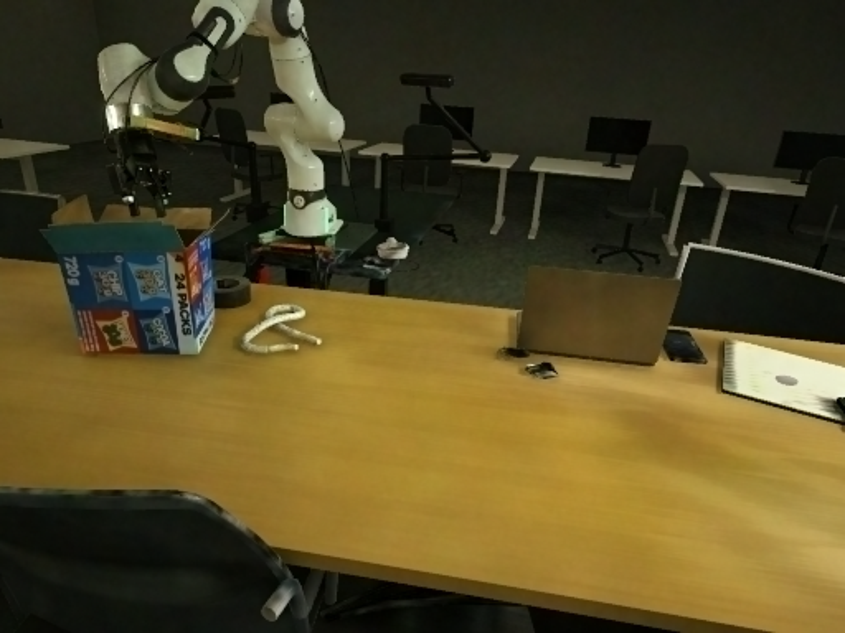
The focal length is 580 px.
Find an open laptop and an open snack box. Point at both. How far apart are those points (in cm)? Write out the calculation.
Open laptop: pixel (631, 307), depth ≈ 121.9 cm
Open snack box: pixel (141, 297), depth ≈ 117.5 cm
Difference in the image plane ≈ 101.6 cm
Depth difference = 121.9 - 117.5 = 4.4 cm
Total distance = √(difference in the image plane² + depth difference²) = √(101.6² + 4.4²) = 101.7 cm
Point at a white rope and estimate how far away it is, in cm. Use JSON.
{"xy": [276, 320], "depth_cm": 135.7}
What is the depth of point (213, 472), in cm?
89.8
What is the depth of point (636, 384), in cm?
122.1
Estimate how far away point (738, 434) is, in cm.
107.1
